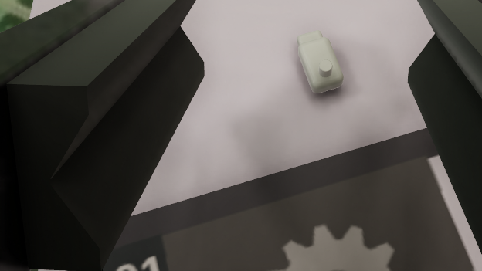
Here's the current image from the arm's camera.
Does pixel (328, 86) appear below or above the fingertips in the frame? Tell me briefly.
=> Pixel (328, 86) appears below the fingertips in the frame.
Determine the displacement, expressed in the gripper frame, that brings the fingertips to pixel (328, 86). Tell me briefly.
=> 5 millimeters to the right, 17 millimeters down and 14 millimeters forward to get there.
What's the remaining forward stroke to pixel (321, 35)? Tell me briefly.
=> Approximately 23 millimeters.
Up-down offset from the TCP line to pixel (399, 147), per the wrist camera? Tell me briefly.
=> Pixel (399, 147) is 27 millimeters down.
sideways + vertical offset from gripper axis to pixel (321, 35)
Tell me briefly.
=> That's 3 millimeters to the right and 7 millimeters down.
